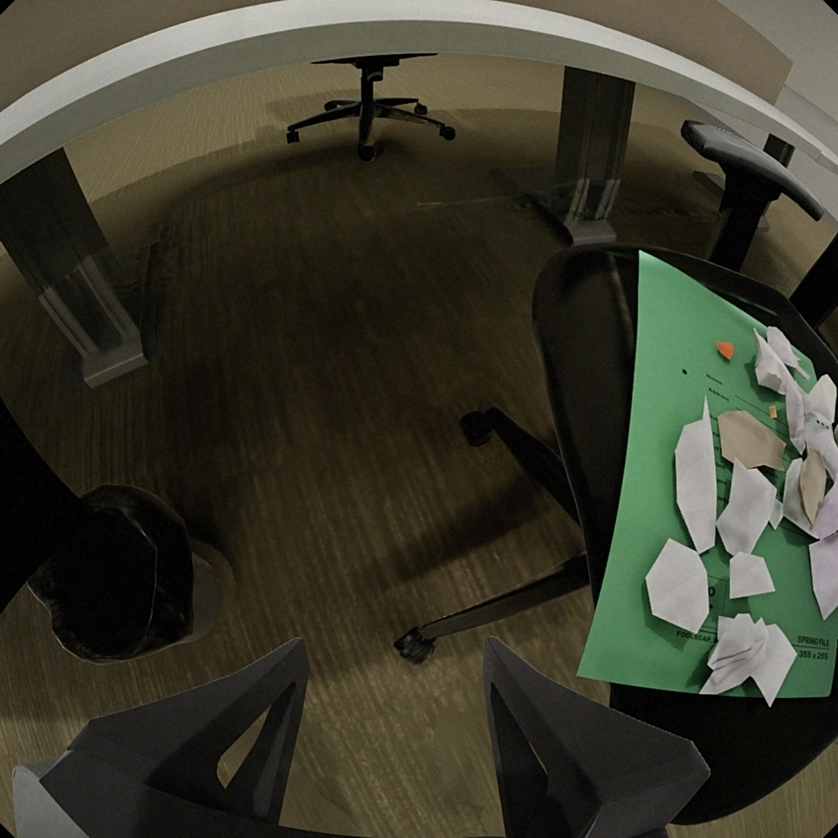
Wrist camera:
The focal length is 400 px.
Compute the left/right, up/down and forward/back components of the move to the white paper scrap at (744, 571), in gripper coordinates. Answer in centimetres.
20.0cm to the right, then 2.7cm down, then 5.8cm forward
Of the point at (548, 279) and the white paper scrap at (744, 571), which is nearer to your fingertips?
The white paper scrap at (744, 571)
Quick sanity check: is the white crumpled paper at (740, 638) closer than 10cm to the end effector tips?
No
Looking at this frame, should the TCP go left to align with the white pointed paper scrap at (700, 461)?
No
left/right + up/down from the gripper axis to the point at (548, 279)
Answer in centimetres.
11.9cm to the right, then 15.7cm up
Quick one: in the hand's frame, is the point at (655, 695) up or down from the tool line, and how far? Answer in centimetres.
10.4cm down
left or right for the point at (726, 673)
Right
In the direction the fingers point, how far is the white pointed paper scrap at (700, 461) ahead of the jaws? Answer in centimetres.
About 10.7cm
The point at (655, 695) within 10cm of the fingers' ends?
No
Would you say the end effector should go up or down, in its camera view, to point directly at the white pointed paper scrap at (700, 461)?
Up
